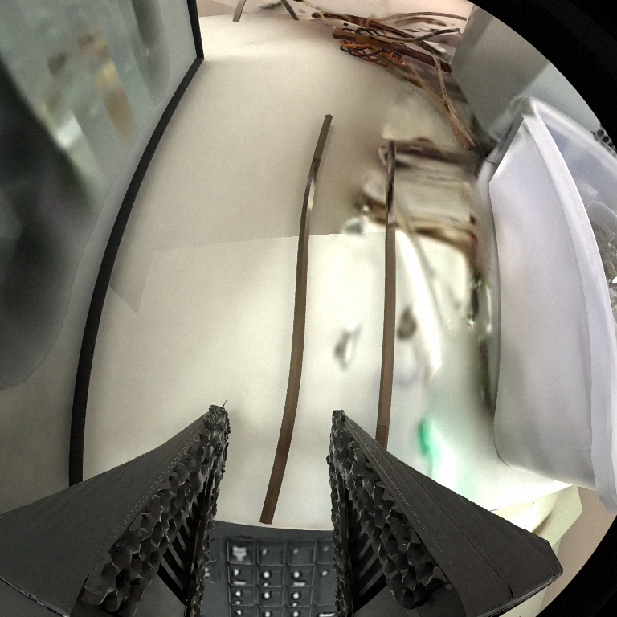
> The gripper should point straight at the bundle wire at pixel (x=442, y=108). How far must it move in each in-plane direction? Answer in inches. Return JSON. Use signs: + is right and up.
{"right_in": 4.5, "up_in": 5.8}
> aim check on pixel (x=300, y=345), tolerance 2 inches
Return JSON.
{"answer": true}
> Along the approach vector, what's the offset from the TCP to the bundle wire at pixel (x=442, y=108)? Answer in inches. Return JSON.
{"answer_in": 5.2}
> Am I closer to pixel (x=101, y=268) or to pixel (x=480, y=81)? Return JSON.
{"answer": "pixel (x=101, y=268)"}
> At what distance from the camera does pixel (x=300, y=345) appear? Answer in inches. Return JSON.
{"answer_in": 4.2}
